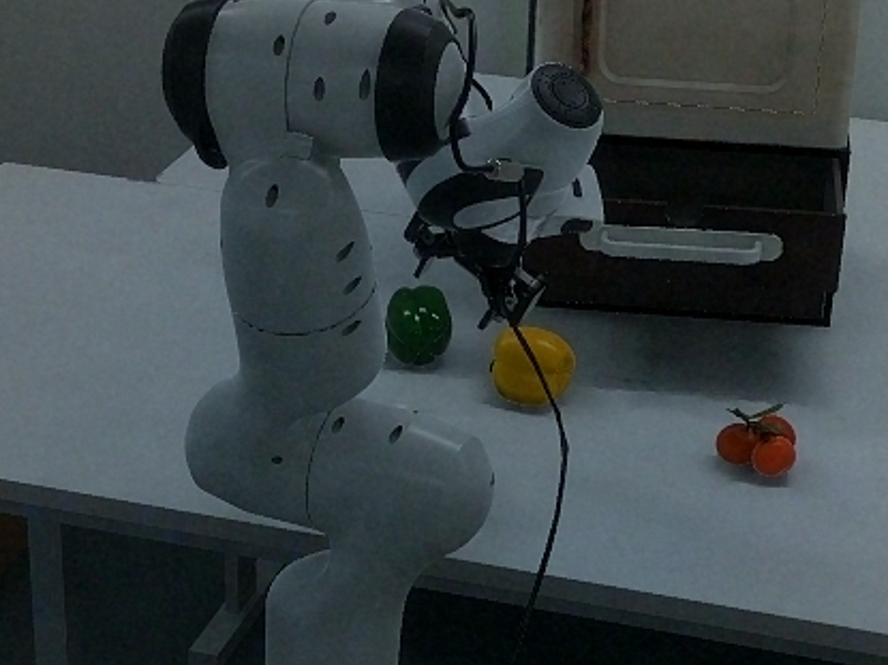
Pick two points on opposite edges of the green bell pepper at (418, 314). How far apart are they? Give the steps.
True size ~ 8.7 cm
Endpoints: (418, 286), (418, 365)
Apparent size = 365 - 286 = 79 px
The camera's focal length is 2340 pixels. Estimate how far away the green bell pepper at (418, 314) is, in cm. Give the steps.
Depth = focal length * true size / apparent size = 2340 * 8.7 / 79 = 257.7 cm
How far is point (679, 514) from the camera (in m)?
2.244
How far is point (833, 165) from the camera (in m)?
2.535
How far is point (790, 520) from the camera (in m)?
2.237
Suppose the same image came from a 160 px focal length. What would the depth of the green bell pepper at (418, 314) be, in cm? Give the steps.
Depth = focal length * true size / apparent size = 160 * 8.7 / 79 = 17.6 cm
